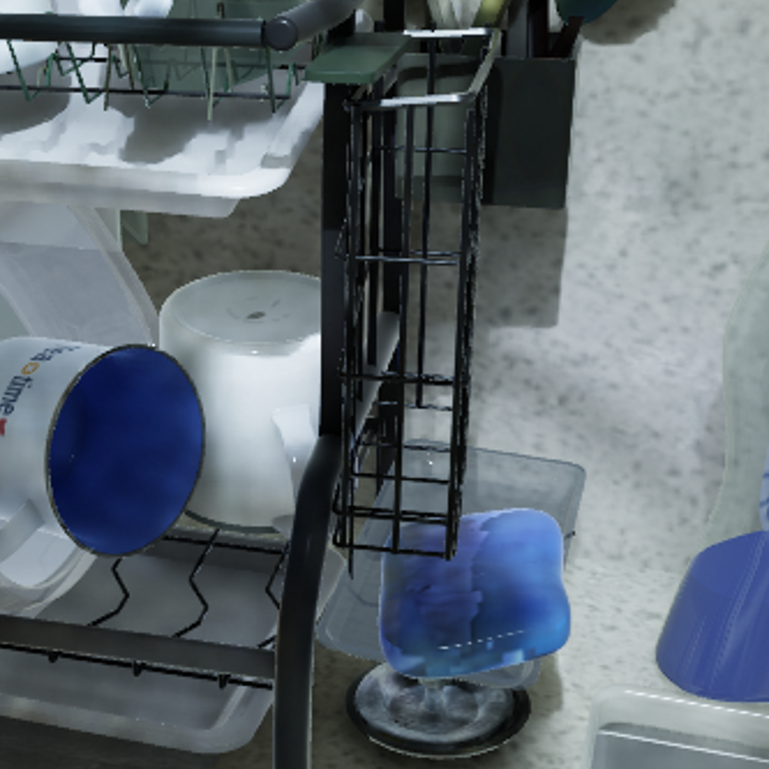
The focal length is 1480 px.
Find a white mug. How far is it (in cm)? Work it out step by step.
Position in the image: (21, 407)
Edge pixels: (73, 341), (73, 542)
Apparent span = 542 − 341 = 201 px
True span ≈ 9.3 cm
Distance from the camera = focal length × true span / apparent span = 1480 × 9.3 / 201 = 68.5 cm
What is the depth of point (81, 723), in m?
0.60
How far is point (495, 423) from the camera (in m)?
0.80
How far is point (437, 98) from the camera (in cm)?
51.2
